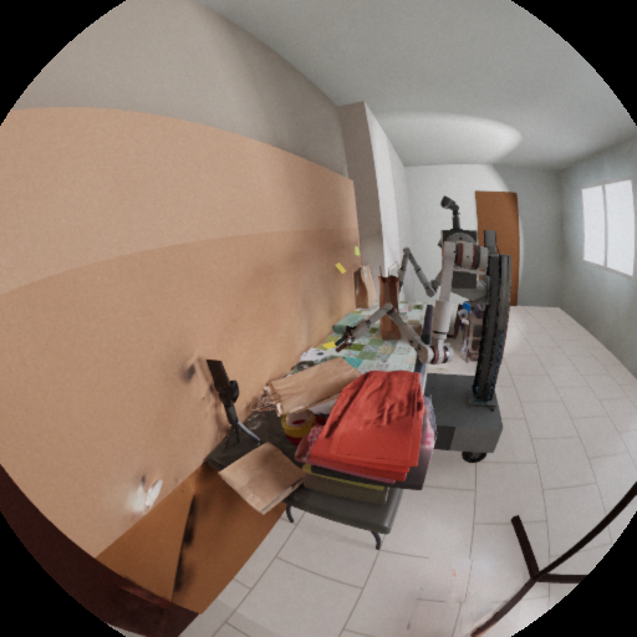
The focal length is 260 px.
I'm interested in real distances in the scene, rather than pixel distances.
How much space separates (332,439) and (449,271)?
690 mm

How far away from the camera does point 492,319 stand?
1102 mm

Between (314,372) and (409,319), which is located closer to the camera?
(314,372)

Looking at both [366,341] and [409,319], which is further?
[409,319]

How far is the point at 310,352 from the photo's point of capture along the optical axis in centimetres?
129.2

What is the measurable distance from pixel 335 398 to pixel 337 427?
318mm

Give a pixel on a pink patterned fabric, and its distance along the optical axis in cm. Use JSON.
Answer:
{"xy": [302, 451], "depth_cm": 56.5}

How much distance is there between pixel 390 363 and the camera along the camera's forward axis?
45.11 inches

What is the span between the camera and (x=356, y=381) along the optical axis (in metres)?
0.813

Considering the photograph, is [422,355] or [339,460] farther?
[422,355]

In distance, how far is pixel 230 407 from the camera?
28.91 inches

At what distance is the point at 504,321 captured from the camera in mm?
1101

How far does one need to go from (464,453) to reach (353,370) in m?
1.012

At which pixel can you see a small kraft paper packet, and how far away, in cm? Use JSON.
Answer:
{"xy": [276, 474], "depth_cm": 61.2}

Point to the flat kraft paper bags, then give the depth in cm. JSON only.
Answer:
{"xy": [295, 398], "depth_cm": 88.1}

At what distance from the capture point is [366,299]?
1983mm

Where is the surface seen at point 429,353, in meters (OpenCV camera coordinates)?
(0.406, 0.129, 0.869)

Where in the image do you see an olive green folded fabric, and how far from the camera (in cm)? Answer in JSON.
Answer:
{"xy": [350, 488], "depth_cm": 52.0}

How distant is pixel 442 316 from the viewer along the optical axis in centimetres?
85.8

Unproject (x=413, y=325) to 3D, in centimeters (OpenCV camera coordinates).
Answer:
(60.6, 4.4, 155.6)

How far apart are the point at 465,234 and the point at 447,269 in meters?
0.291
